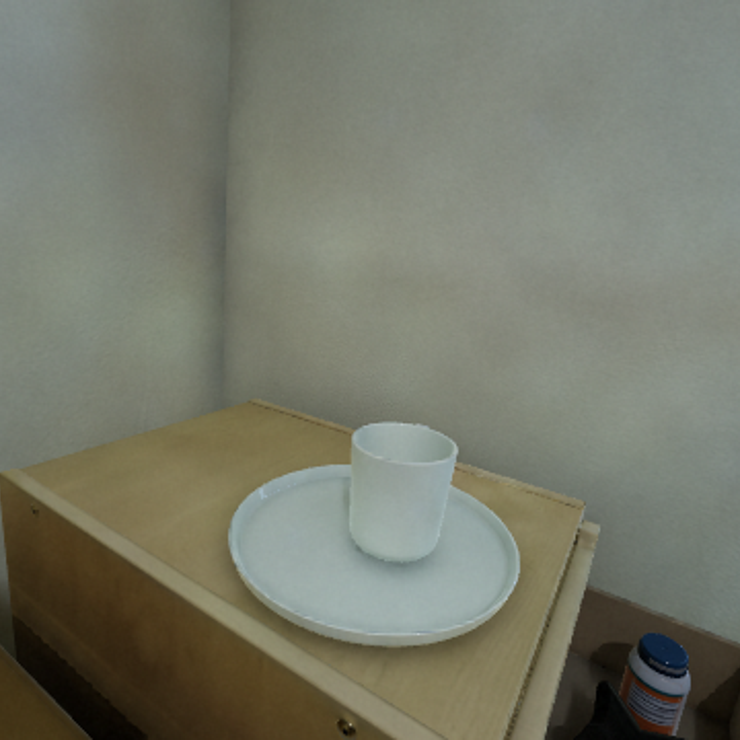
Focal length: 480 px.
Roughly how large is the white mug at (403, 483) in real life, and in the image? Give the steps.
True size ≈ 12.5 cm
Edges: (401, 561), (405, 423)
Apparent size = √((405 − 401)² + (561 − 423)²) = 138 px
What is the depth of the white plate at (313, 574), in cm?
41.7
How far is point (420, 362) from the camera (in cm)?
77.7
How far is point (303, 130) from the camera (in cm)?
82.9
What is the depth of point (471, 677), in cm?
32.3
